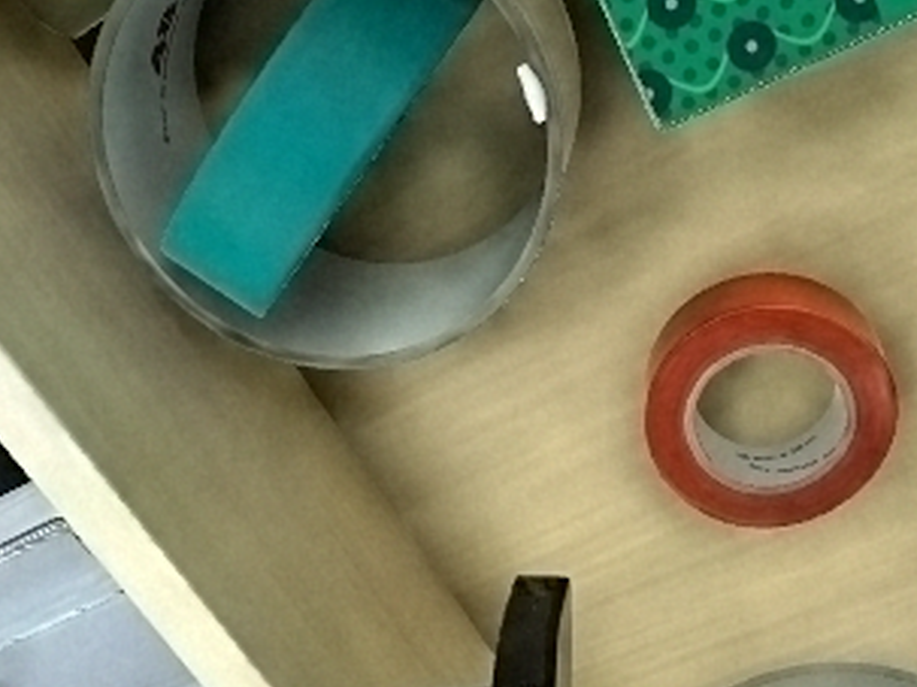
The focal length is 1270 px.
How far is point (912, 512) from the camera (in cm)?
29.9
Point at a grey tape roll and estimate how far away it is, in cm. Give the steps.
Location: (137, 107)
Endpoints: (106, 203), (577, 46)
Size in pixels = √((577 - 106)² + (203 - 46)²) = 496 px
Physical size ≈ 8.8 cm
Depth = focal length · physical size / size in pixels = 1270 · 8.8 / 496 = 22.5 cm
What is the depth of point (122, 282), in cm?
23.8
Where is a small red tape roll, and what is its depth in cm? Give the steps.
Location: (685, 449)
Endpoints: (771, 272), (771, 529)
Size in pixels = 529 - 272 = 257 px
Physical size ≈ 5.6 cm
Depth = focal length · physical size / size in pixels = 1270 · 5.6 / 257 = 27.7 cm
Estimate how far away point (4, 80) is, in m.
0.230
